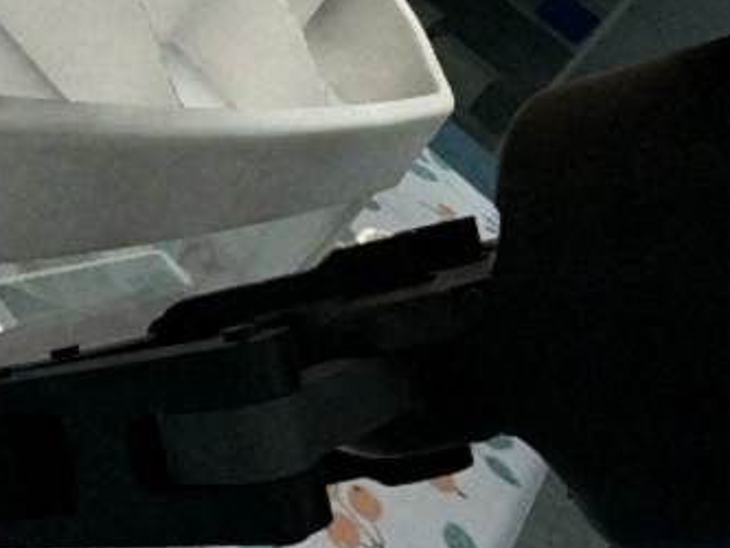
nearer item, pixel 101,110 vs pixel 244,88	Pixel 101,110.
nearer item, pixel 259,82 vs pixel 327,393	Pixel 327,393.
3D distance between pixel 553,457 and pixel 538,404	8 mm.
